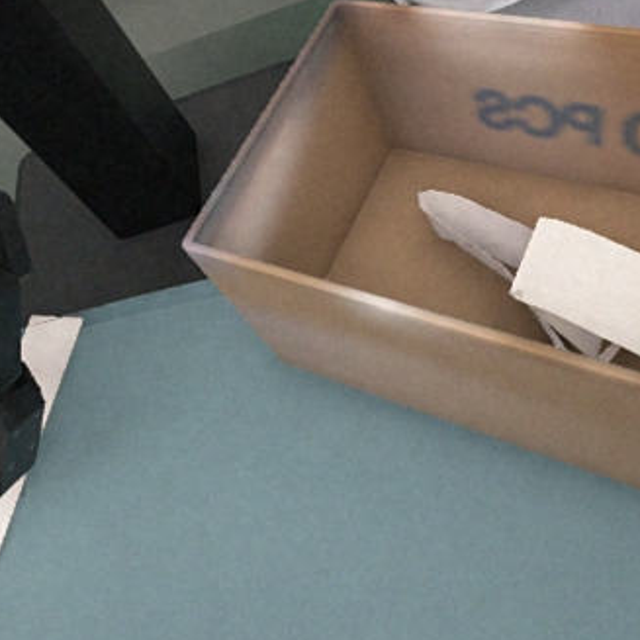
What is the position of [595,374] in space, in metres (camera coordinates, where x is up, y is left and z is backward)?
(-0.015, -0.080, -0.248)

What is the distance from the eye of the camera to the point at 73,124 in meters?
1.09

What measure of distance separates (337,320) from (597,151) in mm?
152

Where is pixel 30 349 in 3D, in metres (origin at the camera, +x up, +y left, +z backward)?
(-0.015, 0.159, -0.467)

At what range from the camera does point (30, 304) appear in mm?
1325

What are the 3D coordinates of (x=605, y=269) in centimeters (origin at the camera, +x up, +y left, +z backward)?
(2.0, -11.1, -33.0)

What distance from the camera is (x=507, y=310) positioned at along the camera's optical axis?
1.258 ft

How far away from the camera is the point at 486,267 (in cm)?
39.6

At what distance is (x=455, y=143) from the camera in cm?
41.6

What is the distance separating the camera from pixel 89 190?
3.962ft

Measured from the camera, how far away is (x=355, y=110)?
1.297ft

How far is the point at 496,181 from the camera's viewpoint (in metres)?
0.42

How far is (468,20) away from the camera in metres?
0.33

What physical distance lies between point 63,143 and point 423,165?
80.7 cm
